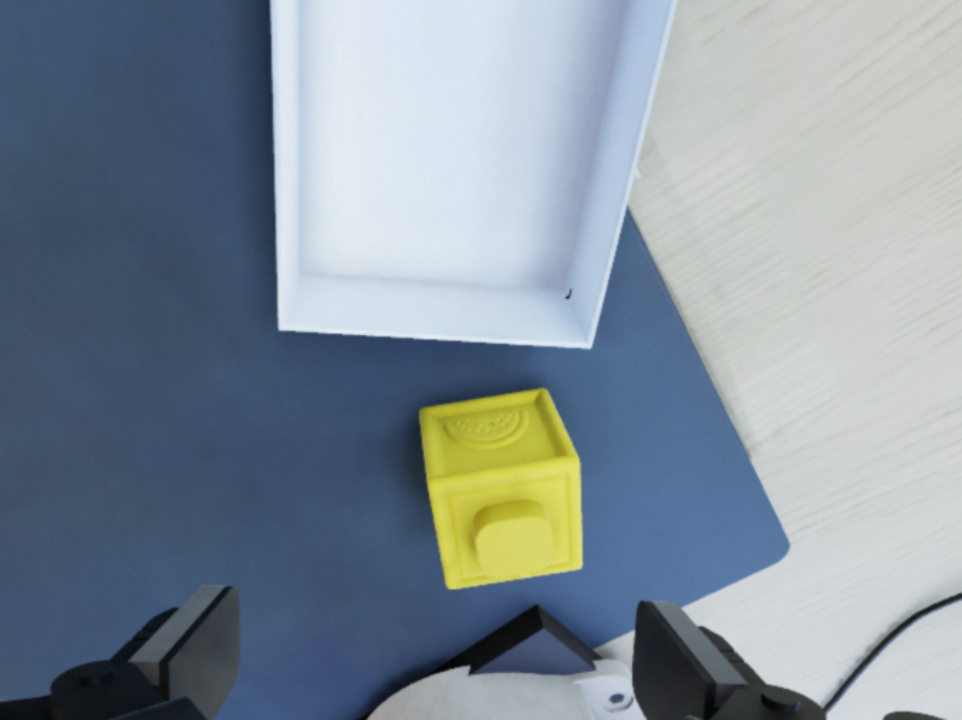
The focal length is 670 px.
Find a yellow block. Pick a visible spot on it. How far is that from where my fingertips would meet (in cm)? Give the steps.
Where the fingertips would meet: at (435, 624), depth ~ 15.0 cm
Yellow block: at (509, 519), depth ~ 22.1 cm
Forward = object depth - fingertip depth = 22.1 - 15.0 = 7.1 cm
Right of the fingertips ~ 2.5 cm
Down from the fingertips ~ -1.5 cm
Total distance = sqrt(forward**2 + right**2 + down**2) = sqrt(7.1**2 + 2.5**2 + (-1.5)**2) = 7.7 cm
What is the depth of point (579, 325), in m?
0.21
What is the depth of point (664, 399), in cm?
27.3
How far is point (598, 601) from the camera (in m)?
0.33
